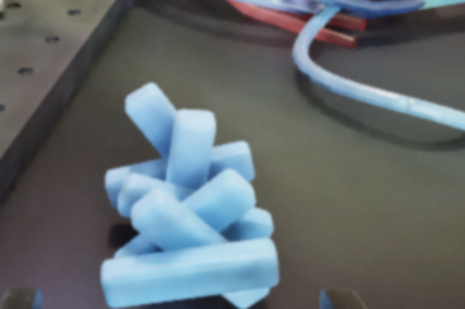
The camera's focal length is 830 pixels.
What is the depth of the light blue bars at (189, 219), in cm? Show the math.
True size ≈ 4.6 cm
Edge pixels: (189, 298), (191, 109)
Size in pixels = √((191 - 189)² + (298 - 109)²) = 189 px
Distance from the camera = focal length · true size / size in pixels = 830 · 4.6 / 189 = 20.2 cm
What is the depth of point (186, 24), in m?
0.348
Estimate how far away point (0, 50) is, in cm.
30.1
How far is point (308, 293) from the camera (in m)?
0.211
